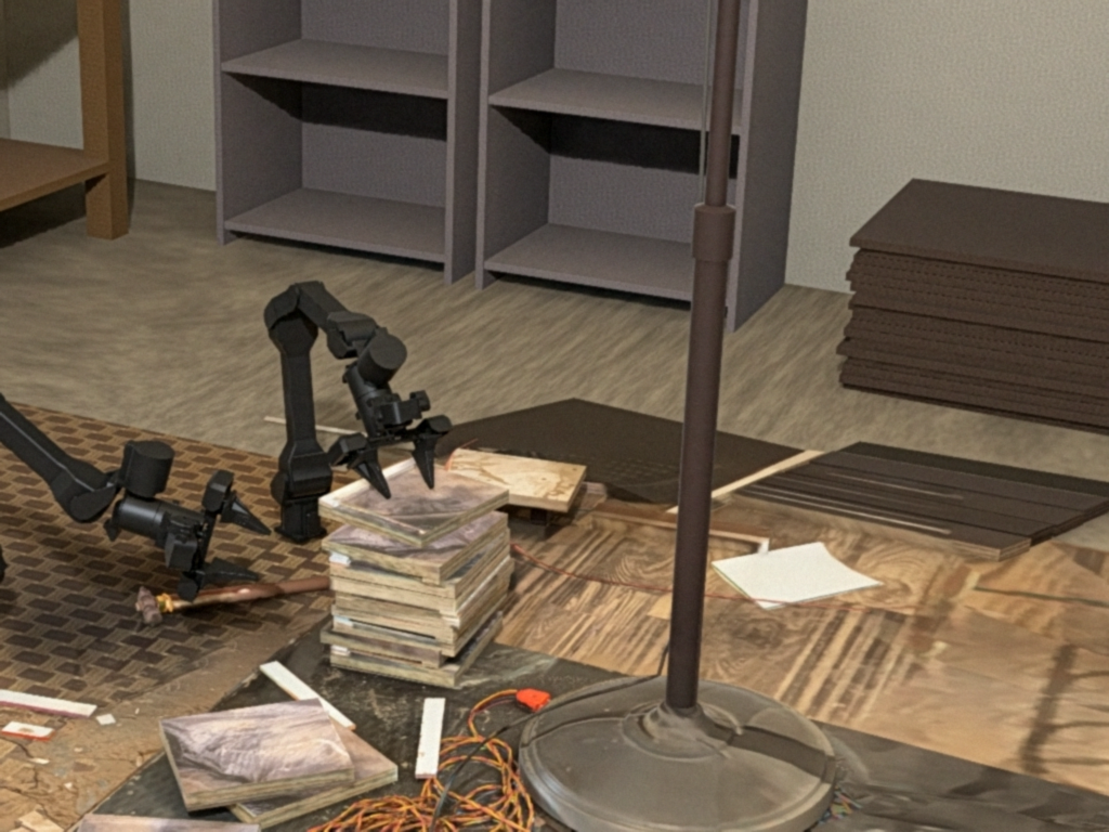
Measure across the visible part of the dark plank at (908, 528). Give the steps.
Real size ≈ 50.3 cm
Opposite edges: (733, 492), (1024, 552)
Apparent size = √((1024 - 733)² + (552 - 492)²) = 297 px
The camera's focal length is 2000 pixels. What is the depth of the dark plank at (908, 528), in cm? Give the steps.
Depth = focal length · real size / apparent size = 2000 · 50.3 / 297 = 338.7 cm
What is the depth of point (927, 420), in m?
3.924
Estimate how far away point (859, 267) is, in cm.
397.8
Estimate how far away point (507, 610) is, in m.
3.072
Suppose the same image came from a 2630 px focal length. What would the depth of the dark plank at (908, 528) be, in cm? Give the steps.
Depth = focal length · real size / apparent size = 2630 · 50.3 / 297 = 445.4 cm
